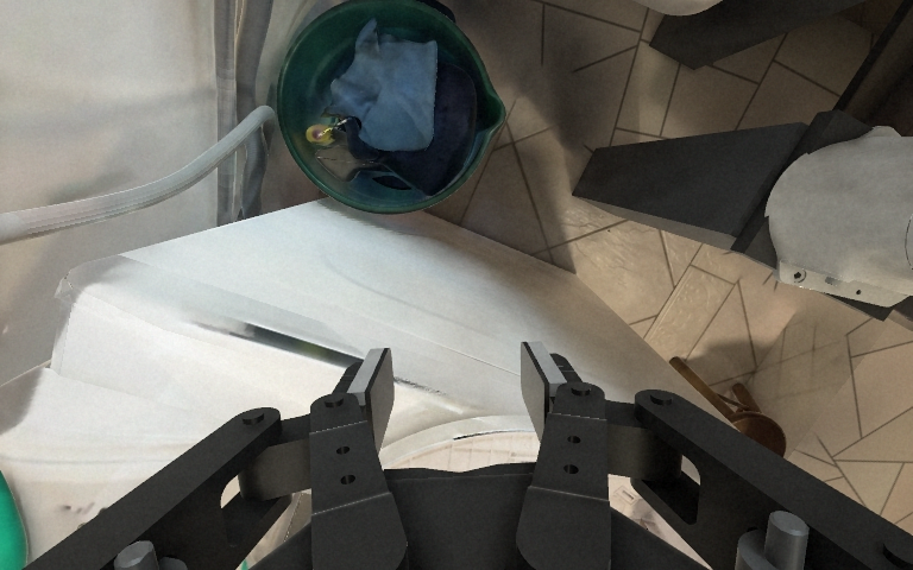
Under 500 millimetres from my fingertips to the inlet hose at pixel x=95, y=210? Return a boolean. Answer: true
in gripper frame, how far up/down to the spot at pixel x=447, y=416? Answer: down: 109 millimetres
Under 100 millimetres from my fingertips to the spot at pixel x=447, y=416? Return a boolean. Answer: false
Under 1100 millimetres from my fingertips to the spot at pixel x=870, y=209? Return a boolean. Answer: true
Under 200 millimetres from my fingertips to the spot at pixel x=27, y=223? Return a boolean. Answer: false
